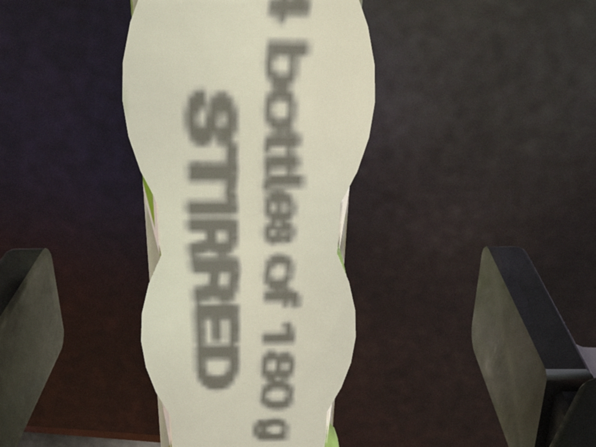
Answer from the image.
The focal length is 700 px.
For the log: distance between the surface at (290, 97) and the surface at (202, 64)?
roughly 2 cm
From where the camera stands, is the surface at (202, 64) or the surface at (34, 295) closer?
The surface at (34, 295) is the nearer one.
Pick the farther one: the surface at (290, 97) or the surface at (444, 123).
The surface at (444, 123) is more distant.
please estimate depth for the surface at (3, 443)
It's 10 cm away.
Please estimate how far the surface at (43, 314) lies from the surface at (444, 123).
Approximately 18 cm.
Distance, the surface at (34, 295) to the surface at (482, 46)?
19 cm
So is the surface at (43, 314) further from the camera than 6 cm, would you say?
yes
